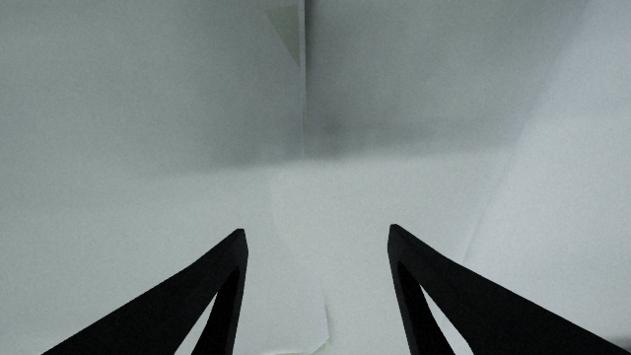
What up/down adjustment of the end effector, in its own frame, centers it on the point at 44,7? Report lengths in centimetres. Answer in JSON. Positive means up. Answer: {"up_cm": 8.4}
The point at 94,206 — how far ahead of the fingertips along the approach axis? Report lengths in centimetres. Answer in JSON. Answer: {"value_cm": 4.7}
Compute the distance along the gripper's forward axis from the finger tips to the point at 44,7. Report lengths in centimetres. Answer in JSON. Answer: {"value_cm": 4.5}
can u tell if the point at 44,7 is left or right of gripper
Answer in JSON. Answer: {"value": "left"}
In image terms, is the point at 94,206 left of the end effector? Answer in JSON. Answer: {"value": true}
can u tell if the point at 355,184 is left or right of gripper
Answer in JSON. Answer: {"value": "right"}
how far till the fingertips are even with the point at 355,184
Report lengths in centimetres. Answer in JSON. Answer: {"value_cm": 5.0}
